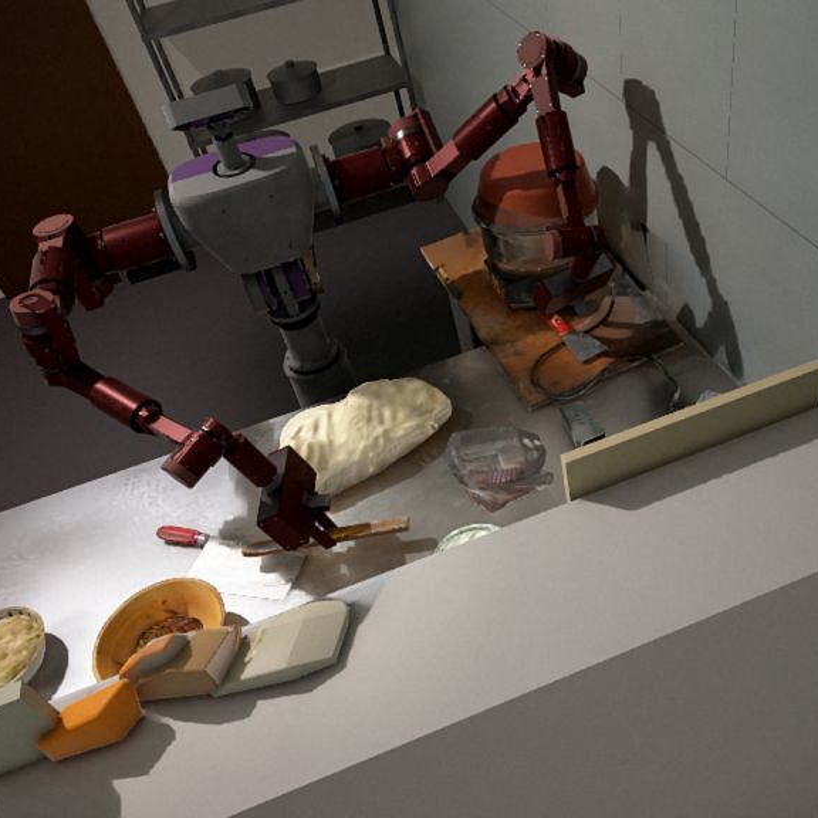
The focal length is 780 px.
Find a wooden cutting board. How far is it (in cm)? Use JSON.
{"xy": [519, 352], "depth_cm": 174.6}
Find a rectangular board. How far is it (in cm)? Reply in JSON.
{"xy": [804, 389], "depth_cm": 115.6}
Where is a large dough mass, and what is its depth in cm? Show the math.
Pixel: (372, 429)
Opposite edges: (349, 393), (387, 467)
Size in pixels = √((387 - 349)² + (467 - 393)²) = 83 px
Real size ≈ 16.7 cm
Depth = focal length · real size / size in pixels = 780 · 16.7 / 83 = 156.9 cm
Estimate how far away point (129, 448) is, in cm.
296.4
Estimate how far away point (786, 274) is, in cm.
128.2
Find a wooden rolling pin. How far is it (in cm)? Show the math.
Pixel: (375, 531)
Opposite edges: (329, 536), (411, 522)
Size in pixels = √((411 - 329)² + (536 - 522)²) = 83 px
Real size ≈ 14.9 cm
Depth = focal length · real size / size in pixels = 780 · 14.9 / 83 = 140.0 cm
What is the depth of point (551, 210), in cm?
169.7
